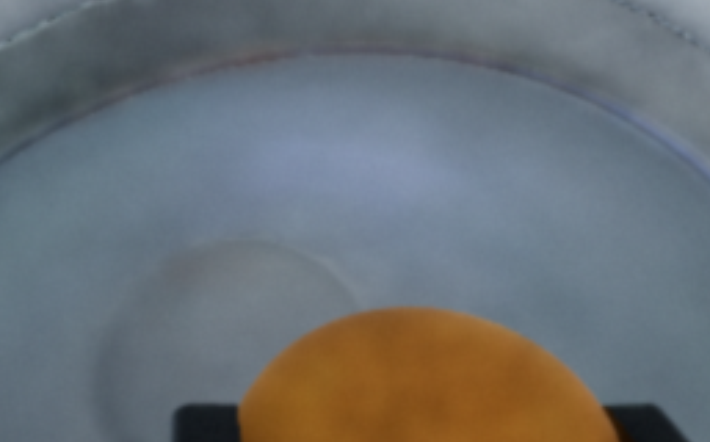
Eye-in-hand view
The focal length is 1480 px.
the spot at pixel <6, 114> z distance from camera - 15.8 cm
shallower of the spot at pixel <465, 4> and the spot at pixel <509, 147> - the spot at pixel <465, 4>
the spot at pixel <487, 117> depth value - 21.2 cm
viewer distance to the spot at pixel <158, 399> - 24.7 cm
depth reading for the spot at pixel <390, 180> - 23.4 cm
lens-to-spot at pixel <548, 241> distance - 23.2 cm
